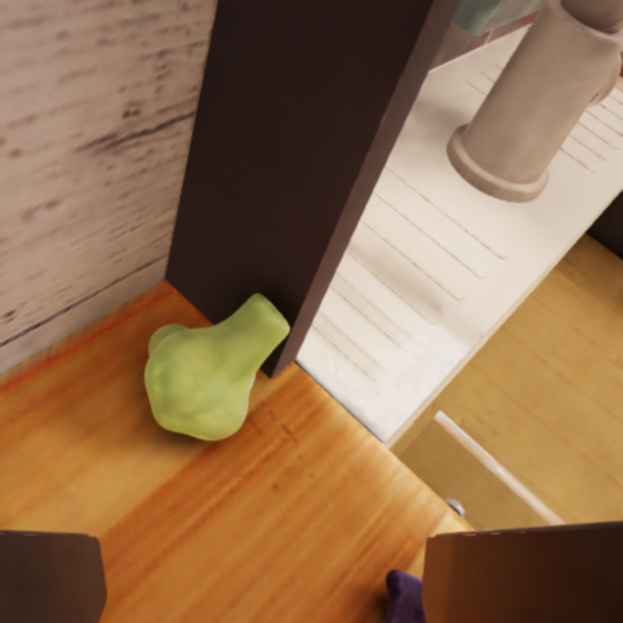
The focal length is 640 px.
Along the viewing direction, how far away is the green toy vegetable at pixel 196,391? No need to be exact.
15 cm, roughly.
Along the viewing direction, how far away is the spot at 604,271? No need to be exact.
43 cm, roughly.
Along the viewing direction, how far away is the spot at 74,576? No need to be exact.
8 cm, roughly.
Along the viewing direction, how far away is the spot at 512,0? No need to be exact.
26 cm, roughly.
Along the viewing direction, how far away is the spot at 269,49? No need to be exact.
13 cm, roughly.
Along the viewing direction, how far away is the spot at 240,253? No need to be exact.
17 cm, roughly.
